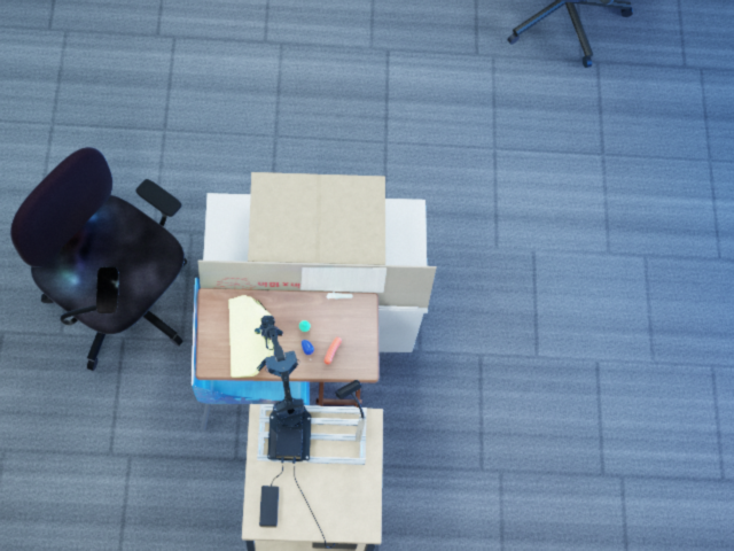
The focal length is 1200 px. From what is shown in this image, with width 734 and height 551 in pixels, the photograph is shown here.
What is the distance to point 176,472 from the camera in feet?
15.771

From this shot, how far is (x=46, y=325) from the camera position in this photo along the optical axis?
5014mm

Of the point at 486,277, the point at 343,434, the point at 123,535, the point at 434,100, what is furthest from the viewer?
the point at 434,100

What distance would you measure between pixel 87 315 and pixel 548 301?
195.7cm

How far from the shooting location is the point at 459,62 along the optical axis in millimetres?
5660

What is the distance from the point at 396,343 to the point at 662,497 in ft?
4.108

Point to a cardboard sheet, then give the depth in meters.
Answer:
[260, 276], 4.374 meters

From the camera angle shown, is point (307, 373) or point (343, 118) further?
point (343, 118)

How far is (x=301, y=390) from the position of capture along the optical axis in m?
4.508

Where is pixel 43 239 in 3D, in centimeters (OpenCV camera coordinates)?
(-122.1, -13.6, 452.8)

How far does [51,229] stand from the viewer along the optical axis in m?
4.536

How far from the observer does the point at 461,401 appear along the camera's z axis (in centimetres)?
500.4

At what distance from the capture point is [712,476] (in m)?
4.947

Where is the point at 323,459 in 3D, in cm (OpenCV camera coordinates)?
(-15.2, 64.8, 423.2)

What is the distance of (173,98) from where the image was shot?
17.985 feet

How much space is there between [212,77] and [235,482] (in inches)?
74.69

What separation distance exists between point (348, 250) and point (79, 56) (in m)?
1.938

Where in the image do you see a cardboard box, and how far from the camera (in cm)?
(314, 206), 443.9 cm

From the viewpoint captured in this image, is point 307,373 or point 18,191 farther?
point 18,191

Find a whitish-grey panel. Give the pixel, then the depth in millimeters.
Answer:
[353,278], 4386 millimeters
